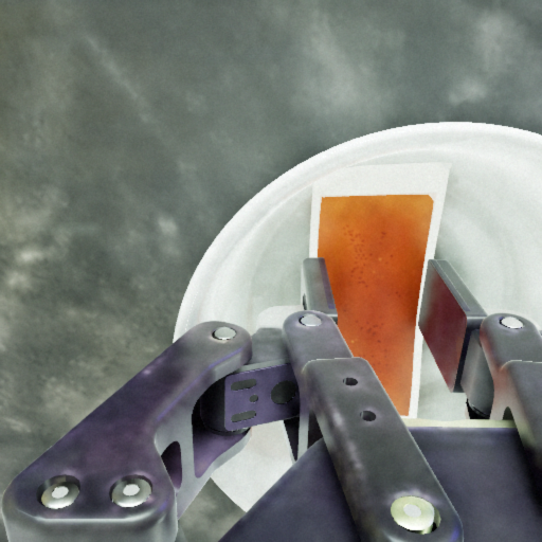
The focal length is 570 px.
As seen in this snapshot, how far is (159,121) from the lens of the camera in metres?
0.16

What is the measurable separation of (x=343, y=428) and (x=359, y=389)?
0.01 metres

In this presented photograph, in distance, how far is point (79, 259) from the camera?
17.7 centimetres

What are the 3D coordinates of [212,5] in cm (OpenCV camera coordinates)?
(-1.5, -6.9, 14.8)

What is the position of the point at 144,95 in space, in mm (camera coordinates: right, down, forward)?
(-35, -49, 157)

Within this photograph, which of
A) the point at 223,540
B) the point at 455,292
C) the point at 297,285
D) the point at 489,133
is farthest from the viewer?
the point at 297,285

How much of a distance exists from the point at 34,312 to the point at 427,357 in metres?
0.13

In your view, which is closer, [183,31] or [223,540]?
[223,540]

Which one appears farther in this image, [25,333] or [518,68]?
[25,333]

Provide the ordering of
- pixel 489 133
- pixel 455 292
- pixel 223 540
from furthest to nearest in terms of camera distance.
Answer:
pixel 455 292, pixel 489 133, pixel 223 540

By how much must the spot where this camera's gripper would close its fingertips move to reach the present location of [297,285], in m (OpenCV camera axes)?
(-0.022, -0.001, 0.001)

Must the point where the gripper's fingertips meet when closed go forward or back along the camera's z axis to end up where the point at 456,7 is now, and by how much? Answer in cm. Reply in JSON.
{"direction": "back", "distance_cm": 2.3}

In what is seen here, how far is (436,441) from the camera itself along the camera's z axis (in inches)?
3.63

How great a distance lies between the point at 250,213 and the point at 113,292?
0.08m

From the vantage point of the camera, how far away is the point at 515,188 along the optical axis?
0.15 m

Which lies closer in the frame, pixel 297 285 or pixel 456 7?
pixel 456 7

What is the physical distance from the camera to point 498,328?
0.398 feet

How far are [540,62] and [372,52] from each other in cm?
4.6

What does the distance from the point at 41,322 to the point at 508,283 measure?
5.85 inches

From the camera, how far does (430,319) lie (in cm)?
16.0

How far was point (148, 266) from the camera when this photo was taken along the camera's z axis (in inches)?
7.01

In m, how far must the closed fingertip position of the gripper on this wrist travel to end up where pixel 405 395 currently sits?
0.04

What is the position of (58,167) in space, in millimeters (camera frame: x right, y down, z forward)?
(-62, -30, 166)

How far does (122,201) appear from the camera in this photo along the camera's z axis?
0.17m

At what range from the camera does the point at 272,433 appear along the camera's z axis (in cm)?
16.8

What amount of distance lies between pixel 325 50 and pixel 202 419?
3.95 inches

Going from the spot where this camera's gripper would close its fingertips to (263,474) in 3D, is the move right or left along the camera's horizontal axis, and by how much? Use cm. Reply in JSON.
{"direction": "left", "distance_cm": 3.2}
